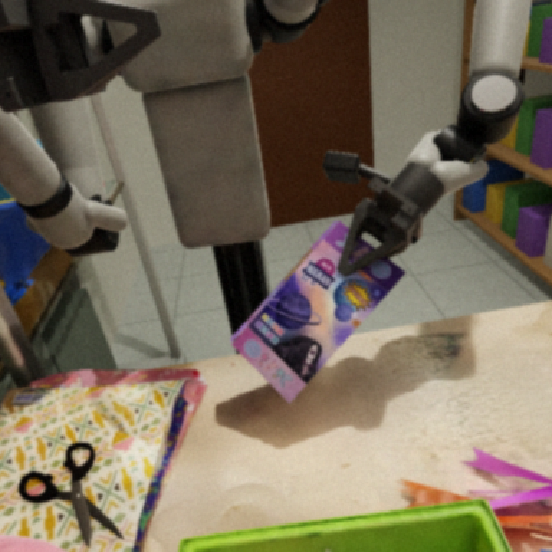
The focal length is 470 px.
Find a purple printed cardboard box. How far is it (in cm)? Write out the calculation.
Location: (312, 311)
Edges: (283, 280), (347, 337)
Size in the image = sqrt((347 - 283)**2 + (337 - 280)**2) = 86 px
Physical size ~ 10.3 cm
Depth = focal length * physical size / size in the image = 470 * 10.3 / 86 = 56.3 cm
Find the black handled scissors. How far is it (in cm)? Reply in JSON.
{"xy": [75, 496], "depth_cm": 52.5}
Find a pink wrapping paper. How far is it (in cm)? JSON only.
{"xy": [194, 383], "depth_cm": 67.6}
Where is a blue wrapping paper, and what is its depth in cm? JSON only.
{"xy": [147, 518], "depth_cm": 49.9}
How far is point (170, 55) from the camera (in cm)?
66.4
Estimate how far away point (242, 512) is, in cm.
49.1
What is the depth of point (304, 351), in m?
0.55
